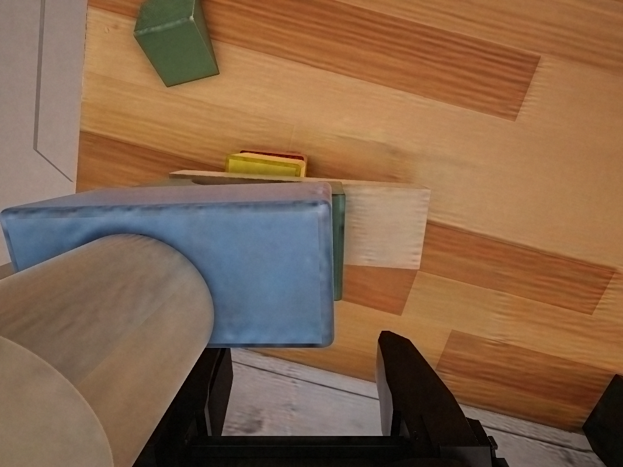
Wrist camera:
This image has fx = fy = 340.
1. In this image, which is closer: the green triangular block @ [177, 42] or the yellow cube @ [241, 160]?
yellow cube
2. Estimate depth: the spot at [539, 169]. [metres] Round it. Number only.
0.18
3. depth from camera for the spot at [586, 166]
[metres] Round it. Number only.
0.18
4. distance the blue block @ [256, 281] and the spot at [285, 10]
[metres] Round it. Number only.
0.16
5. Out of the blue block @ [256, 281] and the spot at [230, 464], which one is the farther away?
spot at [230, 464]
6. How much is the distance from the green triangular block @ [177, 42] to the yellow cube @ [241, 160], in metres? Round it. Number only.
0.08
